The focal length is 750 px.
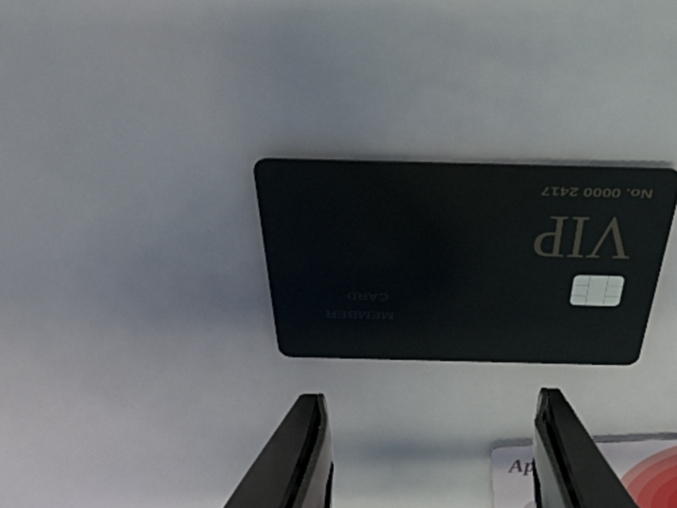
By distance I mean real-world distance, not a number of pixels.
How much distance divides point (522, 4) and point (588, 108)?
0.080 feet

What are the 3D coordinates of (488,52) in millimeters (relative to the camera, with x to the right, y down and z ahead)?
(28, -37, 134)

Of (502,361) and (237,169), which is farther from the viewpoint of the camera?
(502,361)

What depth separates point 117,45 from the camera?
14.3 centimetres

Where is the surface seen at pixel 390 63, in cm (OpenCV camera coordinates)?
(1.0, -3.5, 13.8)

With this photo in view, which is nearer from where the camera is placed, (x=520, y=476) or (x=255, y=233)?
(x=255, y=233)

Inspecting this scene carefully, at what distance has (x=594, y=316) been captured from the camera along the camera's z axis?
0.165 metres

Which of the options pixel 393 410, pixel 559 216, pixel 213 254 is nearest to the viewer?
pixel 559 216

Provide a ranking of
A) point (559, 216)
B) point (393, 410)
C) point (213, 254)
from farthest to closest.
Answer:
point (393, 410), point (213, 254), point (559, 216)

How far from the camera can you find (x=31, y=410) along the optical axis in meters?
0.209

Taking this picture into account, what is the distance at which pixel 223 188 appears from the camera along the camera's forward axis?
15.9 cm

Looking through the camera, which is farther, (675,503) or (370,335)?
(675,503)

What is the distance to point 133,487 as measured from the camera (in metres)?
0.225

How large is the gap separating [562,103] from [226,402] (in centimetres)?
11.5

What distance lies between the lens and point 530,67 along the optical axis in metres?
0.134

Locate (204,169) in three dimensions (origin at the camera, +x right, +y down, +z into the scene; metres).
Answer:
(-0.027, -0.017, 0.157)

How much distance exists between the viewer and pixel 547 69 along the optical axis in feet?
0.441

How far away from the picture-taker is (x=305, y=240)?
0.162 m

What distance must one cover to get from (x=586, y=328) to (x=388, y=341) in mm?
46

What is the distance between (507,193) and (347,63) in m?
0.041

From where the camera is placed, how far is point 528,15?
129 mm

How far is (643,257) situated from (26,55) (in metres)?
0.129
